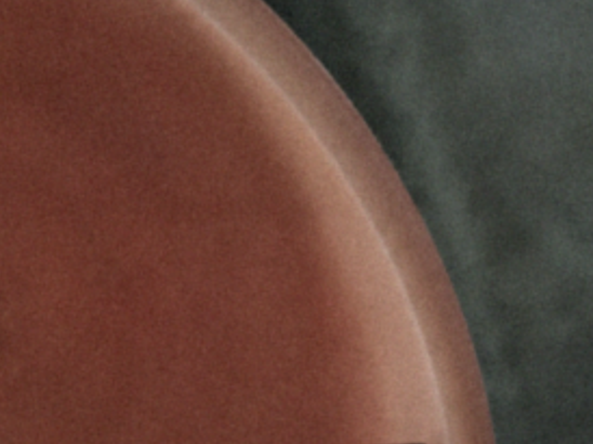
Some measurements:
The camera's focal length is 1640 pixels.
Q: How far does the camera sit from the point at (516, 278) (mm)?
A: 471 millimetres
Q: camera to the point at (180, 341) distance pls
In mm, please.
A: 225 millimetres
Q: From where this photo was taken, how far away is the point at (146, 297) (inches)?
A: 8.9 inches
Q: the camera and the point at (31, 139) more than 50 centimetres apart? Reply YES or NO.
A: NO
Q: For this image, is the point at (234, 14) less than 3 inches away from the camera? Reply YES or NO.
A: NO
